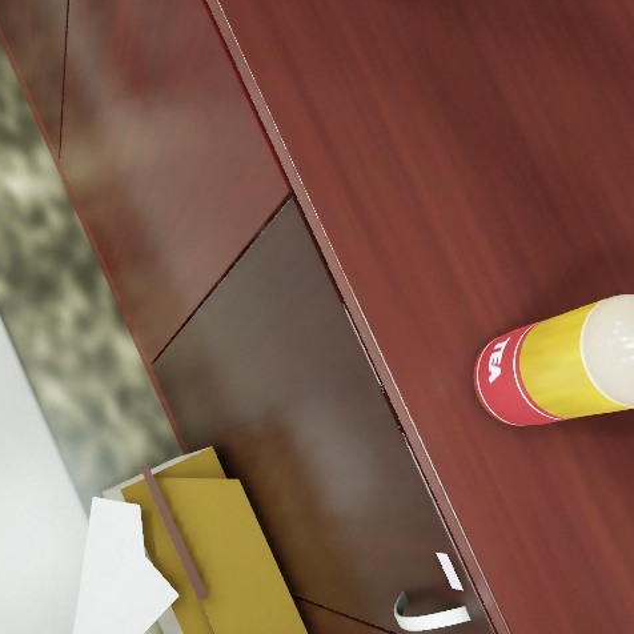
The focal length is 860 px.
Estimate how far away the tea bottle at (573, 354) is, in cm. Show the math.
Physical size ≈ 6.2 cm
Endpoints: (561, 314), (592, 414)
Apparent size = √((592 − 561)² + (414 − 314)²) = 105 px
Depth = focal length × physical size / apparent size = 860 × 6.2 / 105 = 50.8 cm
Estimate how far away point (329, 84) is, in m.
0.62
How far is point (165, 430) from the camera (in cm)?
147.0
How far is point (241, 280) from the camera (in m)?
0.80
